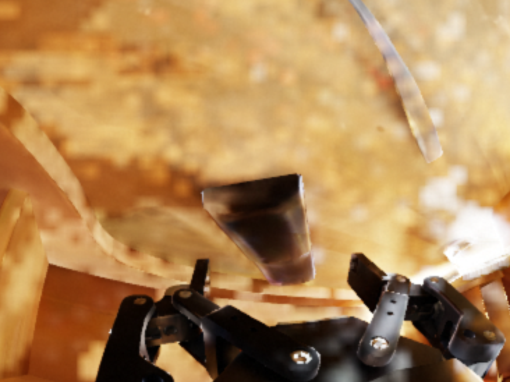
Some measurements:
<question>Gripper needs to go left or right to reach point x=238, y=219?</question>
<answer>left</answer>
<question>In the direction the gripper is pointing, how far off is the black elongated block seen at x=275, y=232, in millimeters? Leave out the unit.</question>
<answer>20</answer>
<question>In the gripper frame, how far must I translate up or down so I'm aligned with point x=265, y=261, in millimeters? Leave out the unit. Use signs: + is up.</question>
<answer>-25</answer>
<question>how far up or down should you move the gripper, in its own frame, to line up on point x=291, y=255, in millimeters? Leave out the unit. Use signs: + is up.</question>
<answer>-18</answer>
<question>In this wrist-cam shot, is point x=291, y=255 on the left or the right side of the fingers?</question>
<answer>right</answer>
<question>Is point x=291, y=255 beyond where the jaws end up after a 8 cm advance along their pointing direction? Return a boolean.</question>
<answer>false</answer>
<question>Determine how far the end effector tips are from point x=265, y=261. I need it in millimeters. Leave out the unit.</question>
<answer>62</answer>
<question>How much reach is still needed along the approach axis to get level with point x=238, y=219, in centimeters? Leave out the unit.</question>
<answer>0.8</answer>
